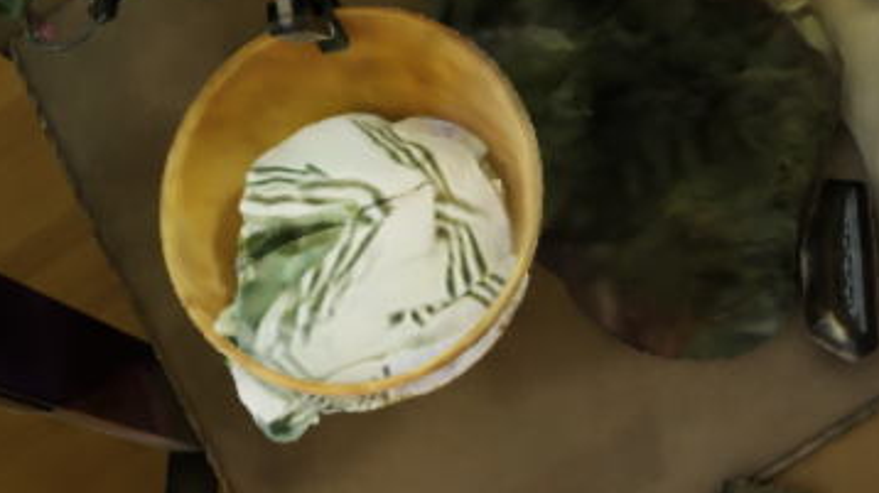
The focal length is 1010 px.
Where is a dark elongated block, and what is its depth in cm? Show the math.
Location: (843, 280)
Edge pixels: (833, 176), (845, 358)
Apparent span = sqrt((845 - 833)^2 + (358 - 176)^2) = 182 px
Actual span ≈ 14.4 cm
Depth = focal length * actual span / apparent span = 1010 * 14.4 / 182 = 79.9 cm
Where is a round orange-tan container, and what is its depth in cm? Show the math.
Location: (197, 212)
Edge pixels: (167, 266), (535, 140)
Apparent span = sqrt((535 - 167)^2 + (266 - 140)^2) = 389 px
Actual span ≈ 28.2 cm
Depth = focal length * actual span / apparent span = 1010 * 28.2 / 389 = 73.2 cm
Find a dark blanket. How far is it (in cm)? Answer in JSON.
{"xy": [683, 155], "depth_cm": 84.9}
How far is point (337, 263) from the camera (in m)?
0.74
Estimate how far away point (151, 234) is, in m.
0.98
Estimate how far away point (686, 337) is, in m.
0.81
